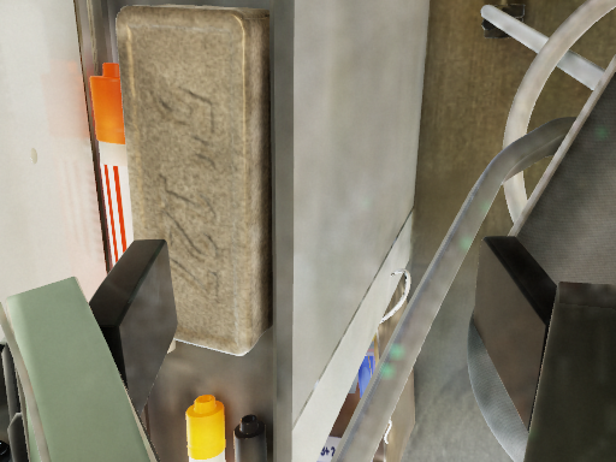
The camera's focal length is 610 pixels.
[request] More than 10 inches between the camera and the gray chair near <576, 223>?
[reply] Yes
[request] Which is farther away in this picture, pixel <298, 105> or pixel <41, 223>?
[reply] Pixel <298, 105>
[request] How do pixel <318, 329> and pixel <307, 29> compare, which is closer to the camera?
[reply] Pixel <307, 29>
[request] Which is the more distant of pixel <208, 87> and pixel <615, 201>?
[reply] Pixel <615, 201>
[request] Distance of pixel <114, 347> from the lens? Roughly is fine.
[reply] 4 inches
